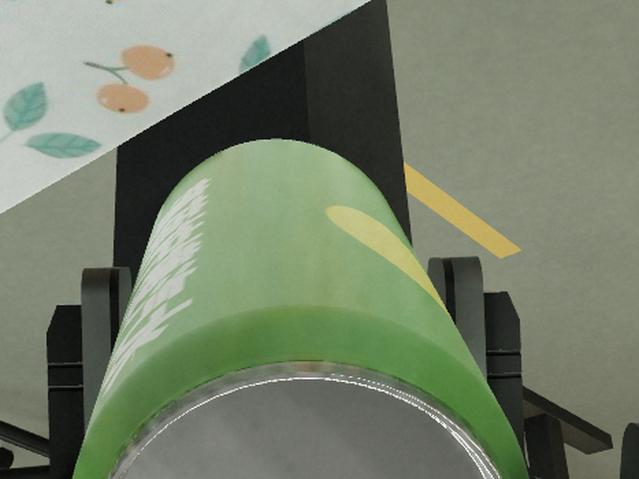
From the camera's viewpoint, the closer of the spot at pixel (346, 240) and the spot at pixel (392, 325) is the spot at pixel (392, 325).
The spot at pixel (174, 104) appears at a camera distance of 0.542 m.
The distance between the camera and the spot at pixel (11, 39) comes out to 0.497 m.
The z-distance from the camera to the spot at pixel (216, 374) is 0.133 m.
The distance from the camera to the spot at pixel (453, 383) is 0.139 m.
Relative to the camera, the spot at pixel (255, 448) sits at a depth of 0.134 m.
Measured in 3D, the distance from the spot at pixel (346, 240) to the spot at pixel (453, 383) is 0.043 m.
